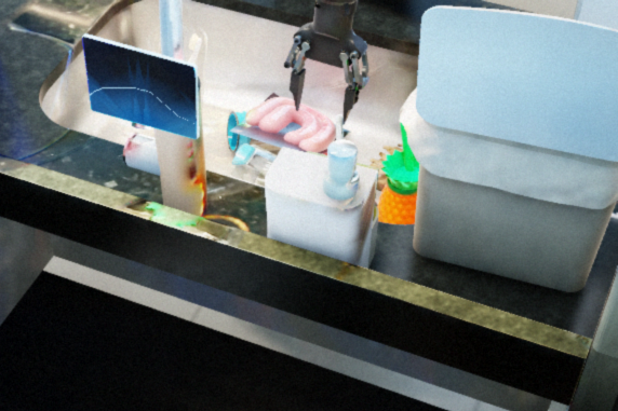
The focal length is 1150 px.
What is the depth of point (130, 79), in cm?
107.8
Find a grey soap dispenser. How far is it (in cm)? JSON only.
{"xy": [292, 210], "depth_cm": 114.3}
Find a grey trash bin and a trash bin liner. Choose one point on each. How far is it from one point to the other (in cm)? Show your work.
Grey trash bin: pixel (505, 66), depth ≈ 99.5 cm
Trash bin liner: pixel (441, 160), depth ≈ 113.3 cm
Offset in the image plane ≈ 6.9 cm
Depth offset = 113.3 - 99.5 = 13.8 cm
Total distance = √(offset in the image plane² + depth offset²) = √(6.9² + 13.8²) = 15.4 cm
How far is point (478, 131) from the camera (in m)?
1.084
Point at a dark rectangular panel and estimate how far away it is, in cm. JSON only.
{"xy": [162, 86], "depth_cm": 106.5}
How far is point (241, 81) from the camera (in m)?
1.679
